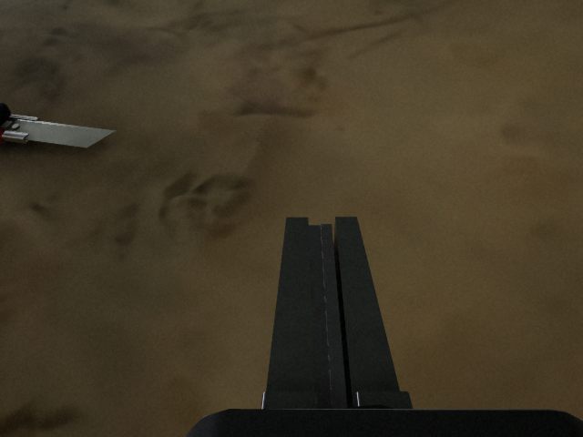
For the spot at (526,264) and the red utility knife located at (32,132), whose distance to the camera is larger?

For the spot at (526,264) versus the red utility knife located at (32,132), the deeper object is the red utility knife located at (32,132).

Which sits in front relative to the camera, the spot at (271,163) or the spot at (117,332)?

Depth-wise, of the spot at (271,163) and the spot at (117,332), the nearer is the spot at (117,332).

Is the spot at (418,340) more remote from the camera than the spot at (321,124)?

no

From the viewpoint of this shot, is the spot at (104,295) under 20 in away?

yes

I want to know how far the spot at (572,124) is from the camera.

Judging by eye, the spot at (572,124) is 13.2 in from the camera.

